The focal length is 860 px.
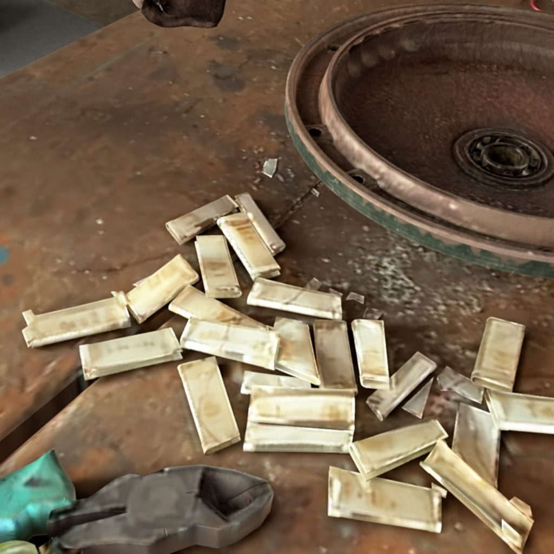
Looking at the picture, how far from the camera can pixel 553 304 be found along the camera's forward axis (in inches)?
13.59

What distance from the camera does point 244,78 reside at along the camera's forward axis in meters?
0.45

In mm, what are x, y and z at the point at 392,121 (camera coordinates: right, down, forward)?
(53, -72, 396)

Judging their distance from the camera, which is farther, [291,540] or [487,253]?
[487,253]

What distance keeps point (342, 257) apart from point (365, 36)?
0.12 m

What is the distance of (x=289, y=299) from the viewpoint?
0.33m

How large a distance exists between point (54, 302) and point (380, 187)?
5.17 inches

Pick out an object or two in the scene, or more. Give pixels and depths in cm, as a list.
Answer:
- cream rectangular block (498, 342): 32.0 cm

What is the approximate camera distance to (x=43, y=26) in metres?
1.08

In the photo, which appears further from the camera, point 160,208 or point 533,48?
point 533,48

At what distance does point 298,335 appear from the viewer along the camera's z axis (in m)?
0.31

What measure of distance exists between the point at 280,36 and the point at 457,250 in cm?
22.4

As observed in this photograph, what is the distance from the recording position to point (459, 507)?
26.8 cm

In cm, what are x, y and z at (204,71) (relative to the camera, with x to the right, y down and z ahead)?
(-3.7, -10.7, 44.5)

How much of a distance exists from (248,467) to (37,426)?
0.07 meters

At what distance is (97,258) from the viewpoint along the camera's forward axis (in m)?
0.34

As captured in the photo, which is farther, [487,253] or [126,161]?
[126,161]

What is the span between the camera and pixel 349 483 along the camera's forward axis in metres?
0.27
